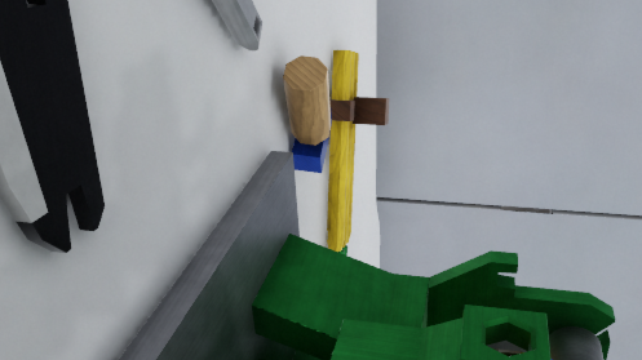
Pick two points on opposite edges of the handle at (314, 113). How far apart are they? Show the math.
True size: about 2.0 cm
Edge pixels: (289, 116), (331, 112)
Size in the image = sqrt((331 - 289)^2 + (116 - 112)^2) = 42 px
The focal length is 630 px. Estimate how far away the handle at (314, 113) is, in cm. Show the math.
Depth = focal length * true size / size in the image = 630 * 2.0 / 42 = 30.0 cm
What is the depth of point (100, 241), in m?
0.154
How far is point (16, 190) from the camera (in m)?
0.118
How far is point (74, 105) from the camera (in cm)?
13.3
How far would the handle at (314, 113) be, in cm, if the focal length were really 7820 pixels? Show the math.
Depth = focal length * true size / size in the image = 7820 * 2.0 / 42 = 372.4 cm
